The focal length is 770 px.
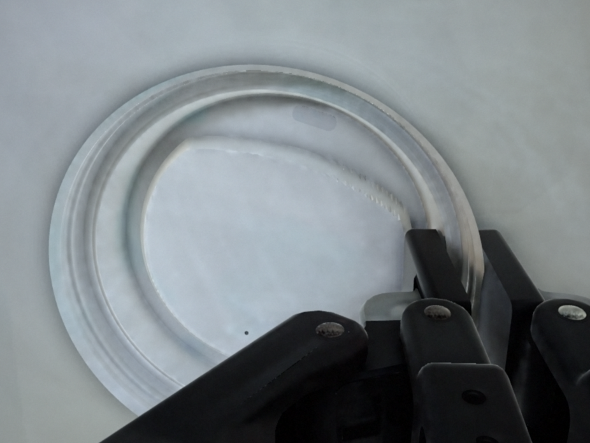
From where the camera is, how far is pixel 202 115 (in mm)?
172

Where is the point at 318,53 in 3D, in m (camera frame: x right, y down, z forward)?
(0.005, -0.037, 0.169)

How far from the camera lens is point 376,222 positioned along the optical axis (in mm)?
171

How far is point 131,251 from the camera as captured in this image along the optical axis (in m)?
0.186

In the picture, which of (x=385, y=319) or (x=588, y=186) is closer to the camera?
(x=385, y=319)

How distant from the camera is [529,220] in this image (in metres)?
0.183

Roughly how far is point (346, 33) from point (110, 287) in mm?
80

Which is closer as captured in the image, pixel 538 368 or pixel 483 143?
pixel 538 368

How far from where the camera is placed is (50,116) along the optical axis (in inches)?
6.88

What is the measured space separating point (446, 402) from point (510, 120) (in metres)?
0.094

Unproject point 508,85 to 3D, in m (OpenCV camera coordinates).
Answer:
(0.048, -0.030, 0.171)

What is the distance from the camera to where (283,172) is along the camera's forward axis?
0.168 m

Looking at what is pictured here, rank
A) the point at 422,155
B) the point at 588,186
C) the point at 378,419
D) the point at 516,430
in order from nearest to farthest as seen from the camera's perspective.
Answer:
the point at 516,430 → the point at 378,419 → the point at 422,155 → the point at 588,186

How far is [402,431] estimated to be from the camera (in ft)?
0.416

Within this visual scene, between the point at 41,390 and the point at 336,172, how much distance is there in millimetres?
100

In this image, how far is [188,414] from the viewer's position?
0.101 metres

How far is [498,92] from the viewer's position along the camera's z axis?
17.2 cm

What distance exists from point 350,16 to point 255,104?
28 millimetres

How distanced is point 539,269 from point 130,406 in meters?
0.103

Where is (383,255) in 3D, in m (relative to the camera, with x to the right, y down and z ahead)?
(0.020, 0.008, 0.175)

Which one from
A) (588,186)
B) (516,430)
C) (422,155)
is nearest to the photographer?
(516,430)

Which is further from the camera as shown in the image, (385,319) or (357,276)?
(357,276)

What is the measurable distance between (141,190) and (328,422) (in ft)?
0.266
